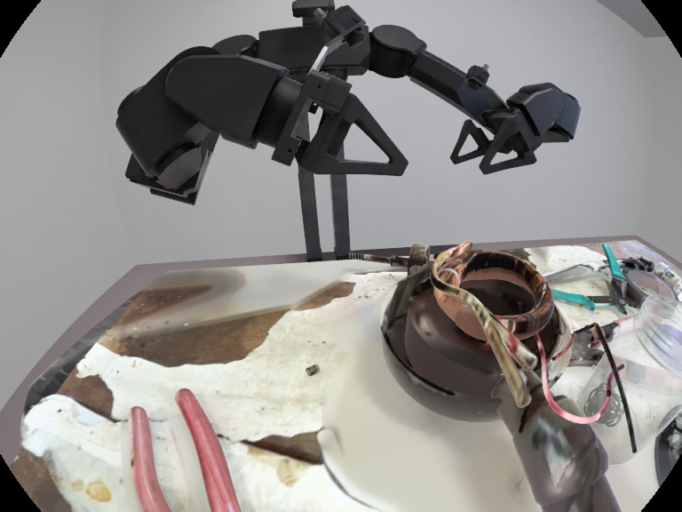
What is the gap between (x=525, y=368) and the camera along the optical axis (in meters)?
0.107

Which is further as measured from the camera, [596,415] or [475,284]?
[475,284]

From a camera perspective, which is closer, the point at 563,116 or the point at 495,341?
the point at 495,341

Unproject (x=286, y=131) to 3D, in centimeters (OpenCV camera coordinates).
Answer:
(-3.3, -7.6, 15.2)

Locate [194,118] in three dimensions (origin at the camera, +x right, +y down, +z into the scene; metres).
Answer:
(-0.105, -0.098, 0.157)

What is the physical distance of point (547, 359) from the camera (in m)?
0.127

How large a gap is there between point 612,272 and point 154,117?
552 millimetres

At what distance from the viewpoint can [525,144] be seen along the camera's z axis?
0.270 meters

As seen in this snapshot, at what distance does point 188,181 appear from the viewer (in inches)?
12.18

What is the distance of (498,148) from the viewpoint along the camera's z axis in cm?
28.1

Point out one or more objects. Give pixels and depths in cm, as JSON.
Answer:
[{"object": "stator housing", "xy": [496, 355], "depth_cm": 11.8}, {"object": "red handled pliers", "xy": [224, 485], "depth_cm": 10.5}, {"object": "scissors", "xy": [578, 268], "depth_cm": 28.8}, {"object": "rotor shaft", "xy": [422, 257], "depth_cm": 29.5}, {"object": "teal handled wire cutter", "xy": [614, 288], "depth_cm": 23.0}]

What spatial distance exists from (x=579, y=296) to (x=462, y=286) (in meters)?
0.197

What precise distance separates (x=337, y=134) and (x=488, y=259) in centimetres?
15.6

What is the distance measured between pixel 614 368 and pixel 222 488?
0.692ft

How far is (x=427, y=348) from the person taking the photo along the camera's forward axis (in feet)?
0.518

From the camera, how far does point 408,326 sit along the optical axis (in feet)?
0.608

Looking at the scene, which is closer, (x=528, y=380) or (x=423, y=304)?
(x=528, y=380)

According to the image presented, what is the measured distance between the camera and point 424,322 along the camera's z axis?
0.175 meters
